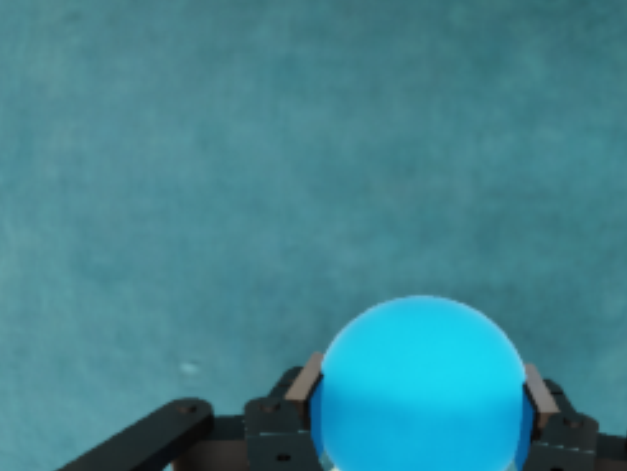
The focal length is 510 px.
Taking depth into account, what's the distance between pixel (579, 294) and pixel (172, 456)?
7.1in
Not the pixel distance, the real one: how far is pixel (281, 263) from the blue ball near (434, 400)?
4.5in
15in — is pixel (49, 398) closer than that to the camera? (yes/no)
yes
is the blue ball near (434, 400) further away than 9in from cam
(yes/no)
no
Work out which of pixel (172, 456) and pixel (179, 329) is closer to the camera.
pixel (172, 456)
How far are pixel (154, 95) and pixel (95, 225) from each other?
2.5in
